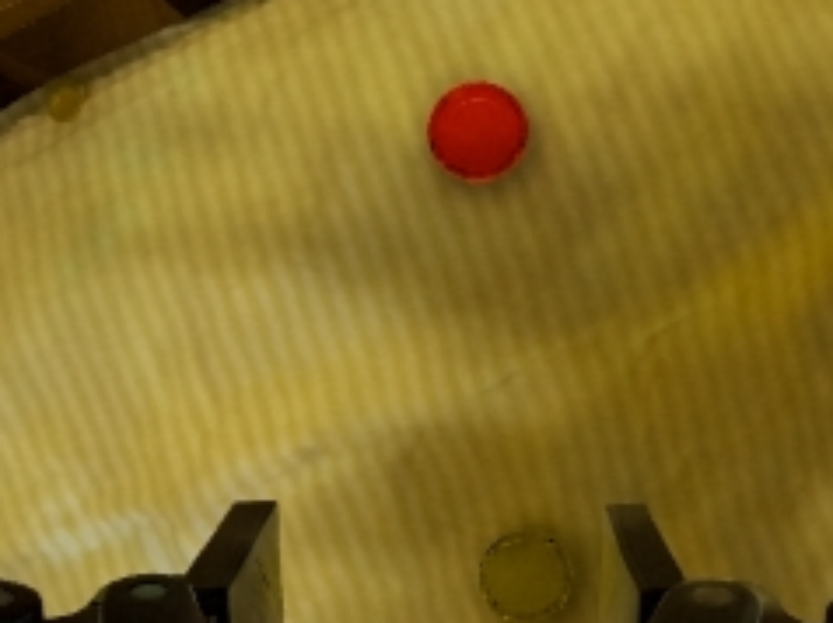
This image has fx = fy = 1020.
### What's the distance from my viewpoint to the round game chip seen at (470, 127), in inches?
12.8 inches

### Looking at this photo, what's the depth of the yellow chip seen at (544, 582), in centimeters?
33.2 centimeters

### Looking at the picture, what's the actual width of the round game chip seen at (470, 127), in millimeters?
32 millimeters

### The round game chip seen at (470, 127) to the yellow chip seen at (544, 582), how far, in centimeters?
15.4 centimeters

